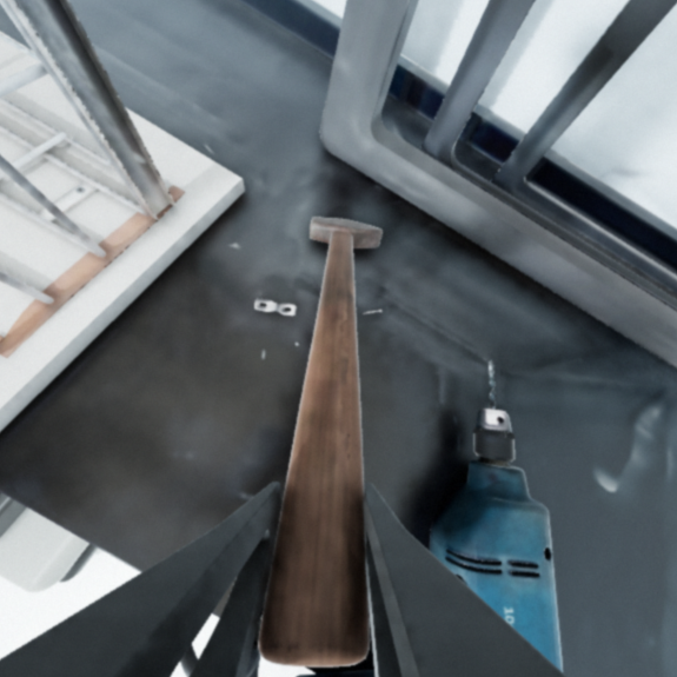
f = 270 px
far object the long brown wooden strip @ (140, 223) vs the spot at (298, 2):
The spot at (298, 2)
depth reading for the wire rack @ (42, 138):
25 cm
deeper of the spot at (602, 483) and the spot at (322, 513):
The spot at (602, 483)
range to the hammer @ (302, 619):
8 cm
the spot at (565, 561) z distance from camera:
24 cm
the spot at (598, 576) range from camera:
24 cm
